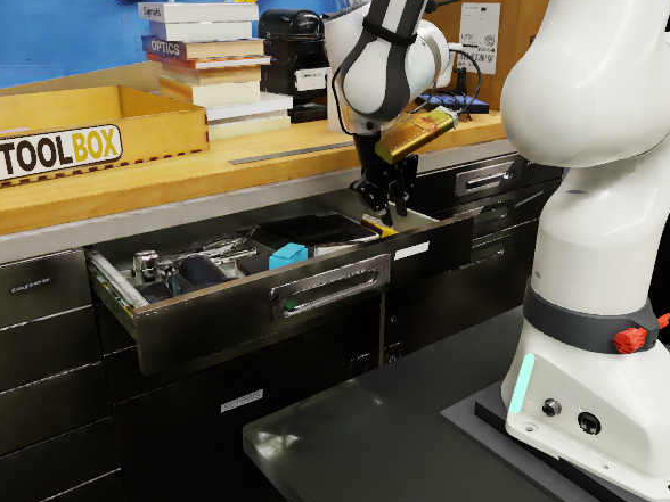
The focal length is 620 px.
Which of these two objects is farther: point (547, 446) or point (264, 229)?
point (264, 229)

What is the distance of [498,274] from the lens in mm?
1483

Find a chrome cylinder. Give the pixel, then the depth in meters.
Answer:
(146, 274), 0.916 meters

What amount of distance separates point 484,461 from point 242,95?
826mm

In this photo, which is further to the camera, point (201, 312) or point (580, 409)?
point (201, 312)

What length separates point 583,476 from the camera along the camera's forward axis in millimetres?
582

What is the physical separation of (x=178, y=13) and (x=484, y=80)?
2.346 ft

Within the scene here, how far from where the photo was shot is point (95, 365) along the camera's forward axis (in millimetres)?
930

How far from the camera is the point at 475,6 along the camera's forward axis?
139.8 centimetres

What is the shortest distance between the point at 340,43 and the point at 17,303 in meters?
0.57

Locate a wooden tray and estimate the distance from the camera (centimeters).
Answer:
(150, 126), 99.4 centimeters

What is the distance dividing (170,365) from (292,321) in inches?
6.87

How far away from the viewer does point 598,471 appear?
1.890 ft

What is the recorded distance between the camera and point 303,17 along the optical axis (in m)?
1.22

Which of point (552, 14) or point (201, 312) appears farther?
point (201, 312)

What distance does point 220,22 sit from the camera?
3.799ft

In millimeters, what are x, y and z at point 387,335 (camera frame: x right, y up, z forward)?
(112, -179, 1310)

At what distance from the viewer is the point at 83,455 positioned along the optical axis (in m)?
0.97

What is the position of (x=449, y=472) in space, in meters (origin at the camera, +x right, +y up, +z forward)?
(0.114, -0.222, 0.618)

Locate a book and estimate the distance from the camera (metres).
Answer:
(196, 46), 1.107 metres
